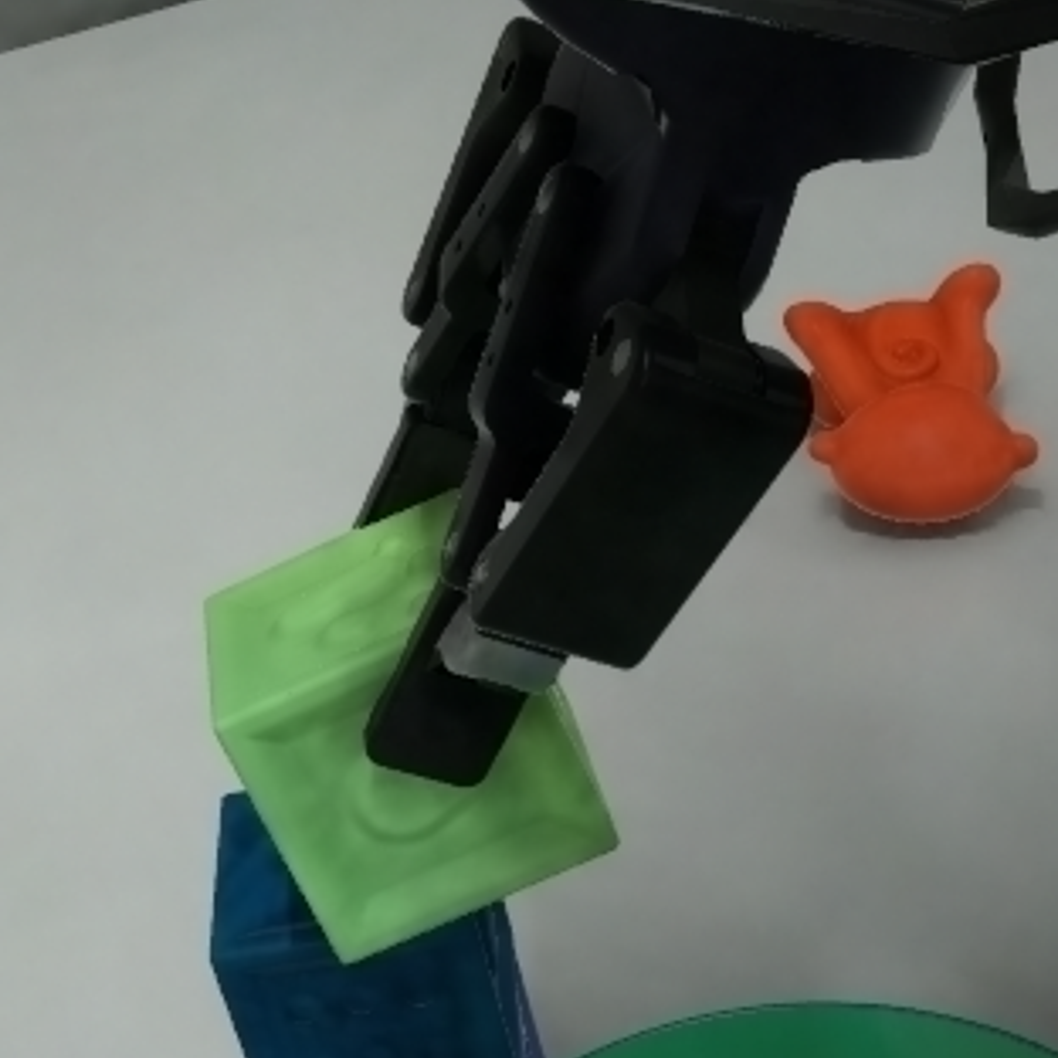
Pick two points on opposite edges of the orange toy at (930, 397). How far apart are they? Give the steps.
True size ≈ 5.3 cm
Edge pixels: (821, 423), (996, 383)
Size in pixels = √((996 − 821)² + (423 − 383)²) = 180 px
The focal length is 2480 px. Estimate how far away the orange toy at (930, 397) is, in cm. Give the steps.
Depth = focal length × true size ÷ size in pixels = 2480 × 5.3 ÷ 180 = 73.0 cm
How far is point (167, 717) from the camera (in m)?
0.762
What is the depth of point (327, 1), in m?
1.234
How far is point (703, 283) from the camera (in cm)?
35.6
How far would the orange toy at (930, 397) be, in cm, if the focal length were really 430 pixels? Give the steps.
Depth = focal length × true size ÷ size in pixels = 430 × 5.3 ÷ 180 = 12.7 cm
